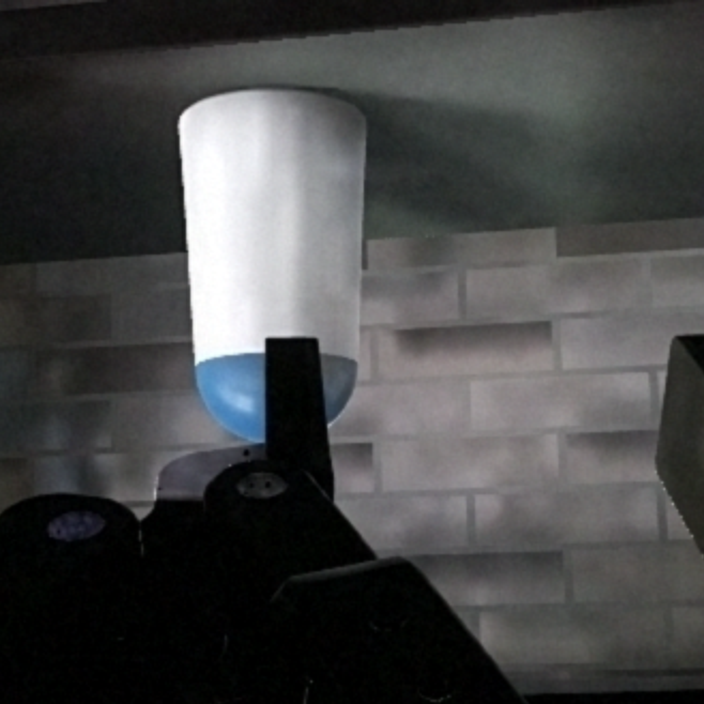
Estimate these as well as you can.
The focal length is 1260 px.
Input: Distance the end effector must still advance to draw level with the white shaker at [296, 221] in centimetres?
Output: 5.3
Input: How far forward, along the gripper's axis, is the surface at [302, 191] from the tips of the jaws in centimetres?
Output: 5.5
Input: how far is the hand from the surface at [242, 349] at the finger tips
Give it in centimetres.
Output: 5.5
